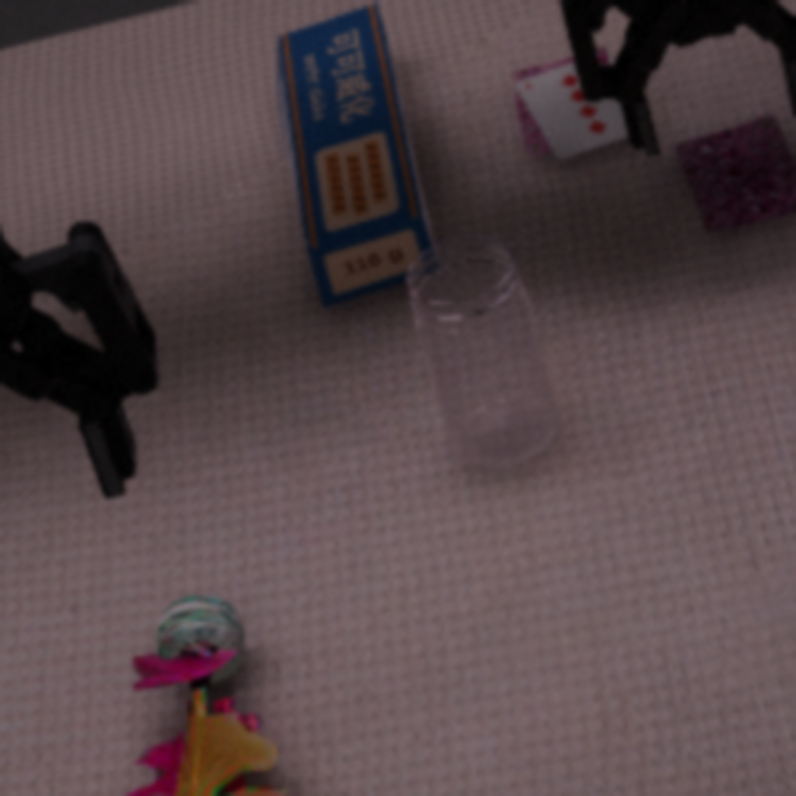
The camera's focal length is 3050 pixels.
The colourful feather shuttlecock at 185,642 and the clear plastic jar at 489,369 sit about 0.20 m from each other.
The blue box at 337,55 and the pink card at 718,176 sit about 0.25 m from each other.
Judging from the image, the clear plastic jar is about 0.12 m long.
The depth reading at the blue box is 1.74 m.
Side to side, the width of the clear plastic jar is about 0.06 m.
